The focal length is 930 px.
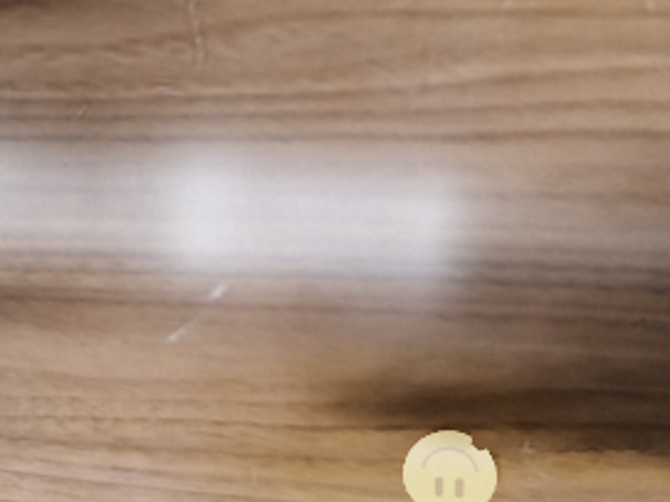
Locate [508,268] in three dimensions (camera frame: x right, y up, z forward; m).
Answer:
(0.044, -0.005, 0.237)

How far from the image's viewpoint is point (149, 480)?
270mm

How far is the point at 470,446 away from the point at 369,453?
0.028m

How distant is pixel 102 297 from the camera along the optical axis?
26.2cm

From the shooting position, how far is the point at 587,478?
24.3cm

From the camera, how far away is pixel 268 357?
10.04 inches

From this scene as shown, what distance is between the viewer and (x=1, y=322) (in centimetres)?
27.0

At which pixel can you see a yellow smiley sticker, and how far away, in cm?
(441, 488), 25.0 cm

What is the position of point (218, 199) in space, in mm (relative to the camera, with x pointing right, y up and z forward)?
(-30, 13, 249)

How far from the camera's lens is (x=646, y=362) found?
0.769 ft

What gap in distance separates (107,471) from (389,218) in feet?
0.373

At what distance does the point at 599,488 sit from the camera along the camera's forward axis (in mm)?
243

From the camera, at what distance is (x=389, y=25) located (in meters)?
0.232

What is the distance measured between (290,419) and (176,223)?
0.062 meters
